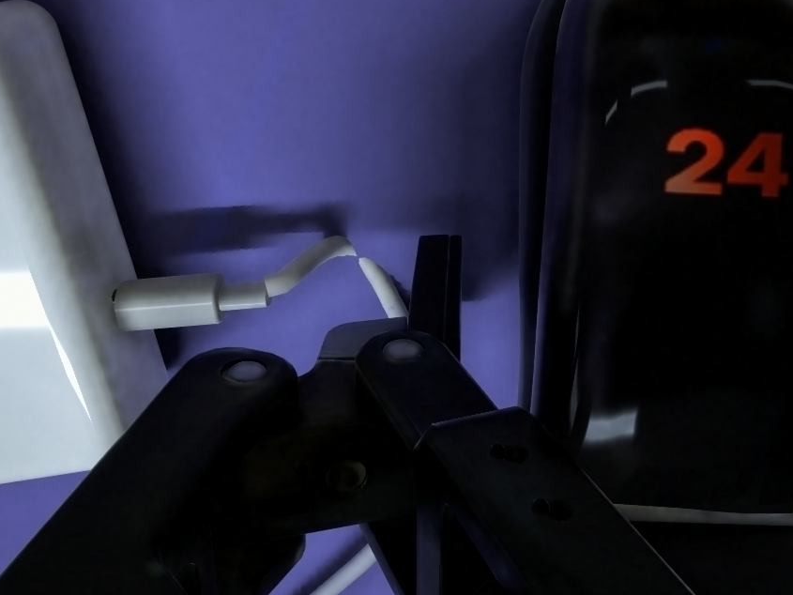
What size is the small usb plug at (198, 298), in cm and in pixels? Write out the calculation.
Real size ≈ 2.4 cm
Edges: (114, 306), (267, 293)
Size in pixels = √((267 - 114)² + (306 - 293)²) = 154 px
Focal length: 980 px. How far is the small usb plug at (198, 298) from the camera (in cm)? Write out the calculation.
Depth = focal length × real size / size in pixels = 980 × 2.4 / 154 = 15.3 cm
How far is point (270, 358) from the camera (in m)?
0.12
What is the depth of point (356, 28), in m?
0.16
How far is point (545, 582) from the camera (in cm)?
7.8
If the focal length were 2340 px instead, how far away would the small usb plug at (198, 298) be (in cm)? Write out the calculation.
Depth = focal length × real size / size in pixels = 2340 × 2.4 / 154 = 36.5 cm
